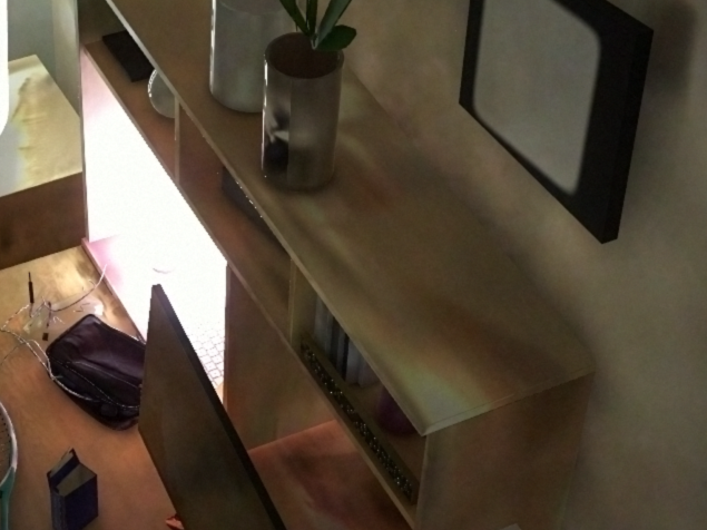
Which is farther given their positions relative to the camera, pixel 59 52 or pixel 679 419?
pixel 59 52

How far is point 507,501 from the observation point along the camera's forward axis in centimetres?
260.8

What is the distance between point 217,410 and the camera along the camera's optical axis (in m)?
2.718

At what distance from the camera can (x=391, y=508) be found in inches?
126.20

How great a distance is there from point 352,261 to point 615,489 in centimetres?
48.2

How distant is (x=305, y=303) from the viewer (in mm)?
2752

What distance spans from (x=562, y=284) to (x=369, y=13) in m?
0.570

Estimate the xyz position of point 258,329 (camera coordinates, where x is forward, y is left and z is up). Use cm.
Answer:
(307.0, 15.5, -10.5)

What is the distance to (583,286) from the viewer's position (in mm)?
2513

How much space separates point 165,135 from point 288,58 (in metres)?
0.546

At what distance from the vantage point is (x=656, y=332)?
238.1 centimetres

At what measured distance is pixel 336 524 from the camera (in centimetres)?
317.2

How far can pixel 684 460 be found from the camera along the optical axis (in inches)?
94.96

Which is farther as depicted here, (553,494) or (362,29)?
(362,29)

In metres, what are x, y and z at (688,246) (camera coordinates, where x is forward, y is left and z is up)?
(2.255, -0.402, 0.022)

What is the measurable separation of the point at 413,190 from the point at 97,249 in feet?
3.521

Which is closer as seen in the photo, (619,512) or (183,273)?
(619,512)
